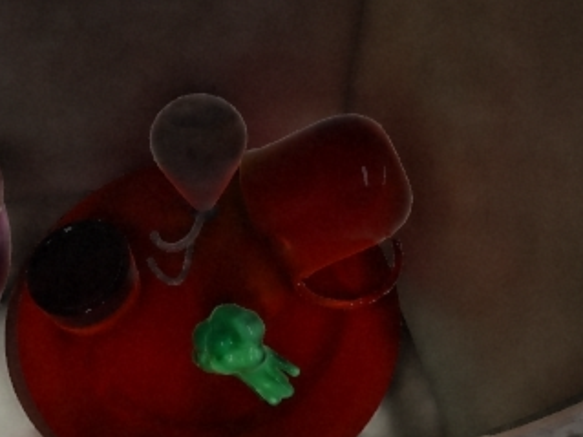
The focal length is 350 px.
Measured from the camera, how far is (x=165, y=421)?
15.7 centimetres

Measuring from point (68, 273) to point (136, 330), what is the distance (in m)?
0.057

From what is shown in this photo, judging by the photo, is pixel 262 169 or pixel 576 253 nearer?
pixel 576 253

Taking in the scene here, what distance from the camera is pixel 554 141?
10.8 cm

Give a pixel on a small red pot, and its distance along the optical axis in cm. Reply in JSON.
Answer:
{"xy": [108, 324], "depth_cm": 16.9}

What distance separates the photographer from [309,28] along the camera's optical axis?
0.733ft

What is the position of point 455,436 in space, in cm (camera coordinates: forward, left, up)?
(16.9, -10.7, -12.9)

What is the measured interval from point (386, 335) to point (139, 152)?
9.04 inches

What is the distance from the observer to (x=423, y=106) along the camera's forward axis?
0.614 ft

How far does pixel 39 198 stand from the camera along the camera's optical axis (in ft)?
0.844

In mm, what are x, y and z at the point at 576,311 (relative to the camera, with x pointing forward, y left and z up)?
(102, -114, -34)

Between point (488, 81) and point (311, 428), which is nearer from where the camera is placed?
point (488, 81)

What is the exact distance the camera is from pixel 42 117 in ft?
0.675

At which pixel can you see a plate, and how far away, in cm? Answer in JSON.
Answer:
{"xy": [13, 372], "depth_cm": 14.7}

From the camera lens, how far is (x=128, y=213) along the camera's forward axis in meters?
0.243

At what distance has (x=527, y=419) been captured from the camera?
4.88 inches

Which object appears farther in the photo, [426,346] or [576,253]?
[426,346]

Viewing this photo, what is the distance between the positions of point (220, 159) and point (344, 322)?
0.125m

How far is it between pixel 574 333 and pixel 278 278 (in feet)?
0.593

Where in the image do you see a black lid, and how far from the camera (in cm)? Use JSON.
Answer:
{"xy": [77, 273], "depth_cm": 16.4}
